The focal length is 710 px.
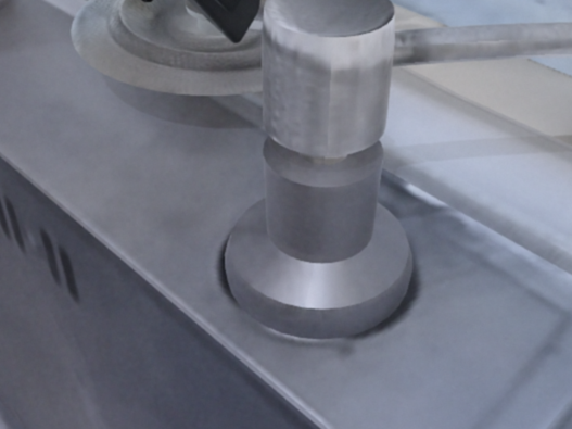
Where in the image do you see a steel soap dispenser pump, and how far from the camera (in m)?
(312, 237), 0.139 m

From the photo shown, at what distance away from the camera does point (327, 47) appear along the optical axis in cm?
11.3

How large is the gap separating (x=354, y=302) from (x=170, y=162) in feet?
0.239

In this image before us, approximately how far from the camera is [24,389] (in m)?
0.311

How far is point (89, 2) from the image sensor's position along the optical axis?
219 millimetres

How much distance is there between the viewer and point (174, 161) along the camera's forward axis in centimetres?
19.1

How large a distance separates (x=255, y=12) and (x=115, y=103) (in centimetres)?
5.0

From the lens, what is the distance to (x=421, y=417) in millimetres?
131

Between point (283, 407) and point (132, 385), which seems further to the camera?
point (132, 385)

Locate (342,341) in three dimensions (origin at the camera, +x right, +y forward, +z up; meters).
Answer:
(0.011, 0.145, -0.026)

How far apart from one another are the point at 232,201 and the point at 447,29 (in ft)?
0.238

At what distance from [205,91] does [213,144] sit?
0.065 ft

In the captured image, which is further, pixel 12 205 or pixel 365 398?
pixel 12 205

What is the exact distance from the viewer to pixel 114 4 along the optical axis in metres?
0.215

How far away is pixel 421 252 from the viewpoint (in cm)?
16.4

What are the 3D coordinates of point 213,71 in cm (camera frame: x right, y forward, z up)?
(-1.9, 18.7, 3.7)

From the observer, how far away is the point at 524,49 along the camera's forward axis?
0.129 m

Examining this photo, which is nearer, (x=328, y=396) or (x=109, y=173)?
(x=328, y=396)
